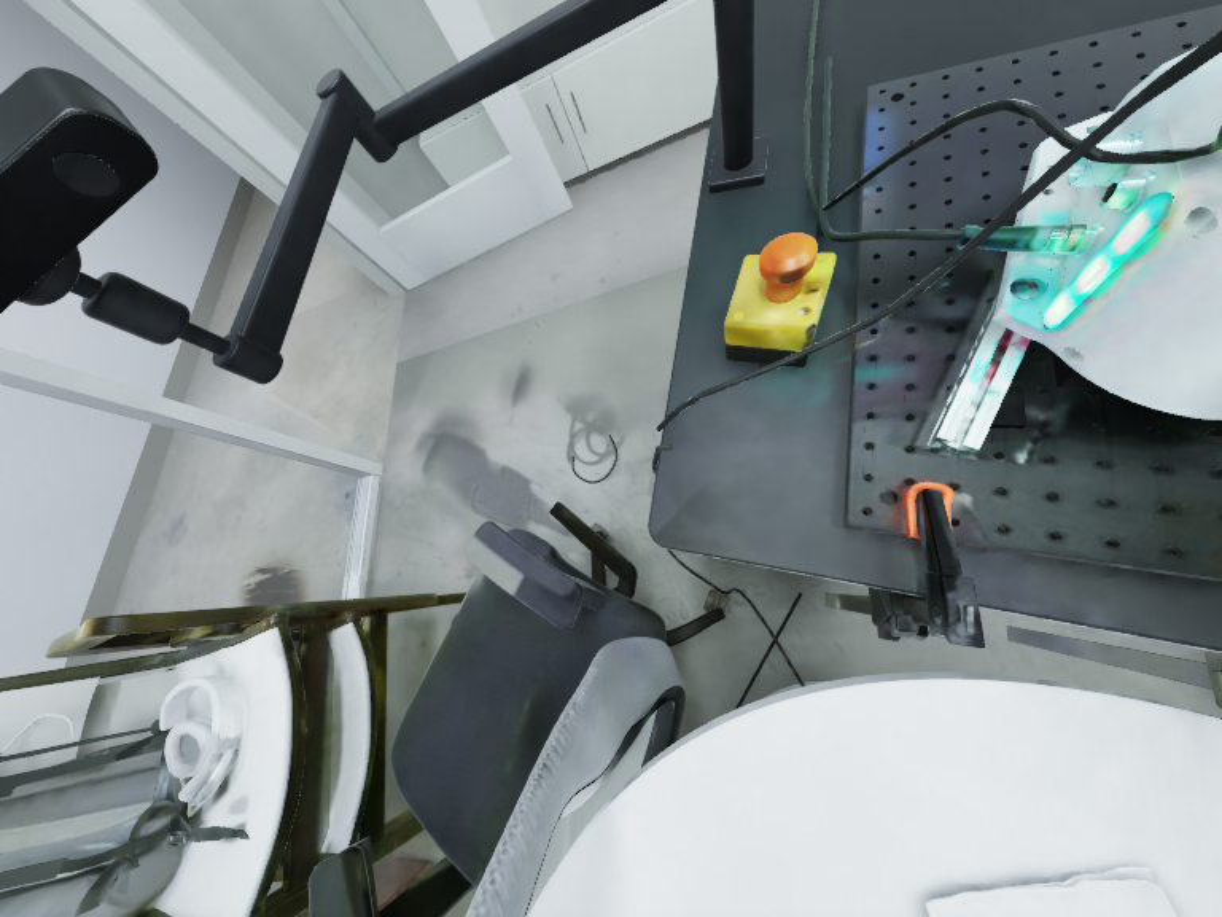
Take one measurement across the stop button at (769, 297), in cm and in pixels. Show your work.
Actual span ≈ 7.2 cm
Endpoints: (735, 287), (820, 312)
Span in pixels = √((820 - 735)² + (312 - 287)²) = 89 px
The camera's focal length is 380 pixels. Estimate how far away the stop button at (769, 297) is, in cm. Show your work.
Depth = focal length · actual span / span in pixels = 380 · 7.2 / 89 = 30.7 cm
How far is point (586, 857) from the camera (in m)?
0.333
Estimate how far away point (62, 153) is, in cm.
15.6
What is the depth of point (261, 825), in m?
0.630
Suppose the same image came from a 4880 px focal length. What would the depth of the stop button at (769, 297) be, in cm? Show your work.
Depth = focal length · actual span / span in pixels = 4880 · 7.2 / 89 = 394.8 cm
